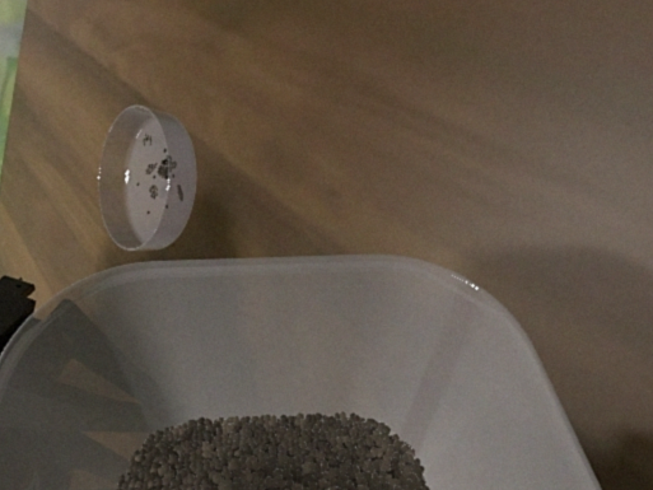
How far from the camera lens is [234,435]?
0.399 feet

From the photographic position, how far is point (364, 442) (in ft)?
0.409

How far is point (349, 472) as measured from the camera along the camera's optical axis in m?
0.119

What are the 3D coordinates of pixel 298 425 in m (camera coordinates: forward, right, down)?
(0.126, -0.009, 0.049)

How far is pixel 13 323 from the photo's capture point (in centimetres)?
17.5

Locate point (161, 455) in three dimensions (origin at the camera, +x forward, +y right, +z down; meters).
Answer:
(0.117, -0.045, 0.055)

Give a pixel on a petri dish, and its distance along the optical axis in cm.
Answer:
(134,208), 31.3 cm

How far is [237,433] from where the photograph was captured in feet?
0.401

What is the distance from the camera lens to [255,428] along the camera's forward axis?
12.4 centimetres

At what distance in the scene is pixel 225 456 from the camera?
11.8cm

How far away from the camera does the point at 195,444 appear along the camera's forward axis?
119 mm

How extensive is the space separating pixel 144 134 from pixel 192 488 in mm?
247

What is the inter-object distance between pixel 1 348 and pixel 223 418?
10.6 centimetres
